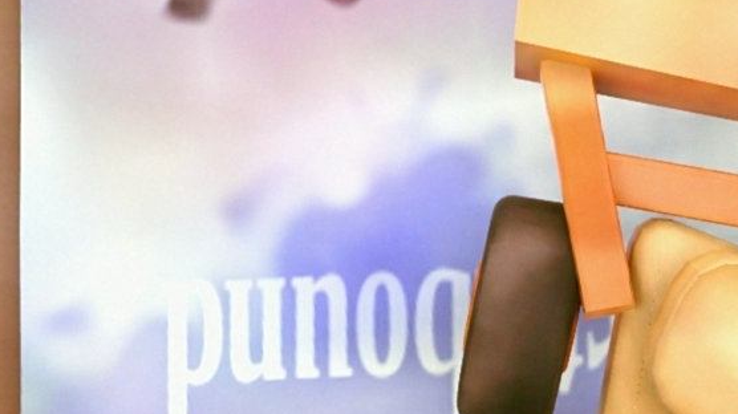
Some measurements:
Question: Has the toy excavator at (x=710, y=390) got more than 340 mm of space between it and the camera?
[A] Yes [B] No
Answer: B

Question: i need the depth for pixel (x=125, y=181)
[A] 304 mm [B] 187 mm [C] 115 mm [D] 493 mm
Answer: A

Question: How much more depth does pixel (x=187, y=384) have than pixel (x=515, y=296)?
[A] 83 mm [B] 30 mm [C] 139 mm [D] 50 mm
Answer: C

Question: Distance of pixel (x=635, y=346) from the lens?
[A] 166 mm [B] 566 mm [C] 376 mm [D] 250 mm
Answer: A

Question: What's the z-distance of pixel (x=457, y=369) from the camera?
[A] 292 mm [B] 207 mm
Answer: A

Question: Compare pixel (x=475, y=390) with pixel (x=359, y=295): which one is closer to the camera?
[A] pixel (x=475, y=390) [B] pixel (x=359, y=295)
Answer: A

